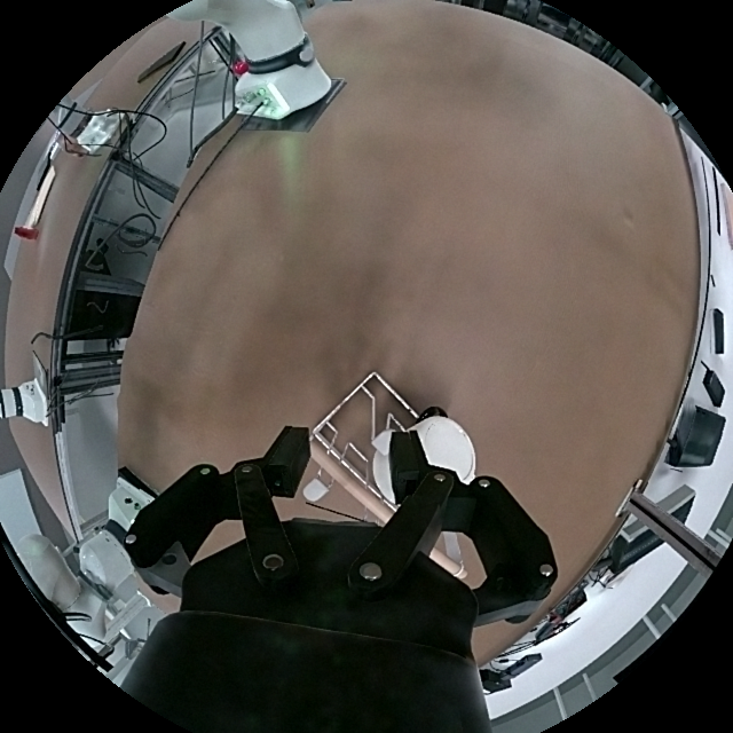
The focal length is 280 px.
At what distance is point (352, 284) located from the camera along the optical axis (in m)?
0.395

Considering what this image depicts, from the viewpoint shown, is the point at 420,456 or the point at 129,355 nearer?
the point at 420,456

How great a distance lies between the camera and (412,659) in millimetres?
24

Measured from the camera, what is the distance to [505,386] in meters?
0.380

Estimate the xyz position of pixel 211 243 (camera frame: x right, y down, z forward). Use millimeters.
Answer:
(-281, -223, 419)

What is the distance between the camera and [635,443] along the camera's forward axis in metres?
0.351

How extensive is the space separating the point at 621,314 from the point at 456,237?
331mm

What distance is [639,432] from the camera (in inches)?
13.70

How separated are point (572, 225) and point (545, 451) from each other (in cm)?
38.4

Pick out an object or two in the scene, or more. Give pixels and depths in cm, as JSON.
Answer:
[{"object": "white wire dish rack", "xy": [359, 491], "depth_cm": 23.7}]

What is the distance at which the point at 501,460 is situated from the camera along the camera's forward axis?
1.277 feet

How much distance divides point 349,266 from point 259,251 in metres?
0.157

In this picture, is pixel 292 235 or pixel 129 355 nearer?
pixel 292 235

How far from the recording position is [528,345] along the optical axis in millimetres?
370

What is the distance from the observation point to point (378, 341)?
398mm

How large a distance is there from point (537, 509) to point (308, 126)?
0.811 metres

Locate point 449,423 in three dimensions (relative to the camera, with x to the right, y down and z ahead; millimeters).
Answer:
(89, 61, 287)

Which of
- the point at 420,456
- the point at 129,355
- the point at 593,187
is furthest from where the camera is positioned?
the point at 129,355
